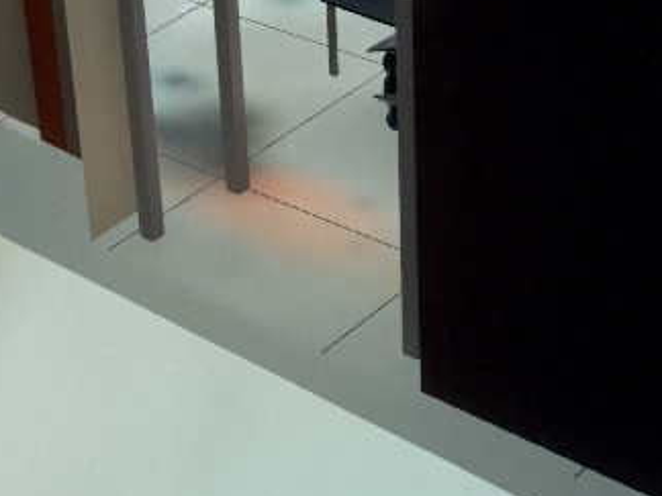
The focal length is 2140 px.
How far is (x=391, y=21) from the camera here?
4348 millimetres

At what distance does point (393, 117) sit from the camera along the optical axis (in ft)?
14.848

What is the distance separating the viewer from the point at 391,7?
4403 millimetres

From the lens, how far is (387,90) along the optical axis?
4573 millimetres

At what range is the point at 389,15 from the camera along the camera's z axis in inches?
172.10

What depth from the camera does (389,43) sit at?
183.60 inches

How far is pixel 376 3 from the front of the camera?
442.2 centimetres
